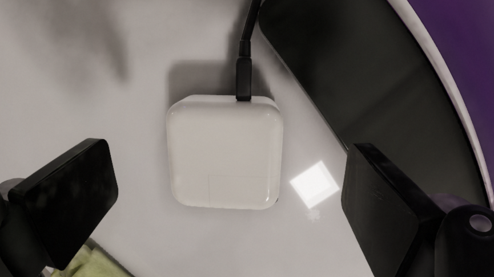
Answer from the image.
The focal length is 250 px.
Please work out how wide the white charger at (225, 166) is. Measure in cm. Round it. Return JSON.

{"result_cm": 4}

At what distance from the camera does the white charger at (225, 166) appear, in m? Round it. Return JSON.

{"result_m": 0.09}

